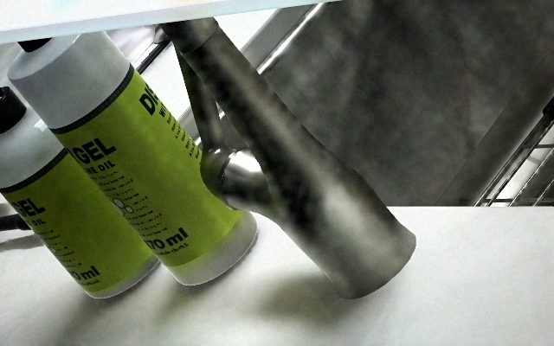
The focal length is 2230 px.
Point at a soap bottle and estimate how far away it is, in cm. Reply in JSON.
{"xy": [98, 83], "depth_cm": 129.3}
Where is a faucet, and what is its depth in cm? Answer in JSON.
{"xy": [327, 192], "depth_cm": 119.8}
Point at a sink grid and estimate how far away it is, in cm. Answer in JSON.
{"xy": [549, 107], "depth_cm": 175.1}
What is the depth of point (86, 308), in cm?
143.5
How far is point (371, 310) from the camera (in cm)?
120.4
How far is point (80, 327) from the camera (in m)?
1.418
